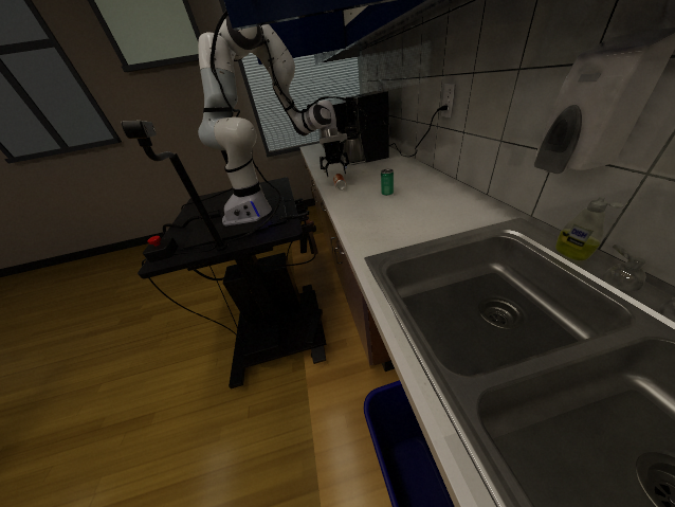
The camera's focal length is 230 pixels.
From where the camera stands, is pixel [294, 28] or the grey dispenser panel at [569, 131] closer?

The grey dispenser panel at [569, 131]

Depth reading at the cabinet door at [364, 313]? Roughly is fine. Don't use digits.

Ninety-six centimetres

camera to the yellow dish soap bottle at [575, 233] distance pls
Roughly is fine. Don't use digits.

Fifty-eight centimetres

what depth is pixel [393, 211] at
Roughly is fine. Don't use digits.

Ninety-five centimetres

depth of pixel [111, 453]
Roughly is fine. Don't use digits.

One hundred sixteen centimetres

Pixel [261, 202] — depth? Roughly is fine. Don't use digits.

One hundred three centimetres

